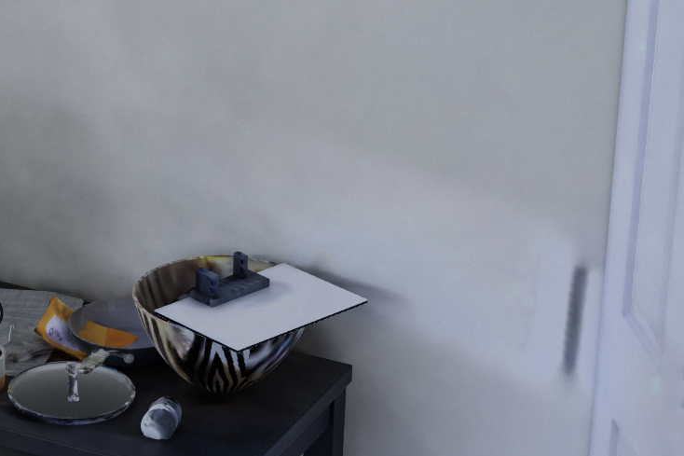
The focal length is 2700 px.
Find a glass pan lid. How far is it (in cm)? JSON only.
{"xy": [52, 388], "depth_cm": 446.0}
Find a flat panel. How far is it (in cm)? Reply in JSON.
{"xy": [283, 294], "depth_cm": 448.6}
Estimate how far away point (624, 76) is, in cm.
419.0
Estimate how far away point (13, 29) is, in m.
4.715
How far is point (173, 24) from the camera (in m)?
4.558
